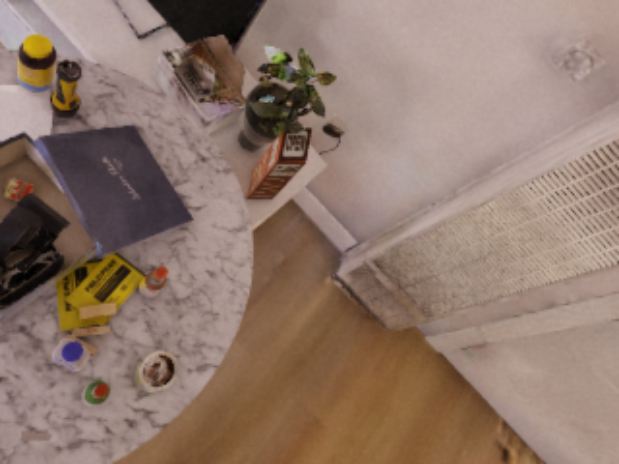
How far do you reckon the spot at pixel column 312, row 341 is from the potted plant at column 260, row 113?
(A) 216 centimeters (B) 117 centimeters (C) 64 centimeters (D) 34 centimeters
(B)
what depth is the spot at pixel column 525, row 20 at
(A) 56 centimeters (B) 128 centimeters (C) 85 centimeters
(B)
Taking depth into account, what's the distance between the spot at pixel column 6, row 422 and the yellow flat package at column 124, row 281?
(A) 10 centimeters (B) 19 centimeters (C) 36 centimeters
(C)
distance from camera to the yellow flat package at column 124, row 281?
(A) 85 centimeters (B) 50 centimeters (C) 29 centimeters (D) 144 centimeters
(D)
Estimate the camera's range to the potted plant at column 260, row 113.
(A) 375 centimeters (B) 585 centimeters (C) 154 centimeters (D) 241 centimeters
(C)
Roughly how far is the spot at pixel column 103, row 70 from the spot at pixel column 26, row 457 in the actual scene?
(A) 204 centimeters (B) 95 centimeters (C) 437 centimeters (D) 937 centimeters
(B)
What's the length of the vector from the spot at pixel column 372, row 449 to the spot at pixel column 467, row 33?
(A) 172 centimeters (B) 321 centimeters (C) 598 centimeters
(A)
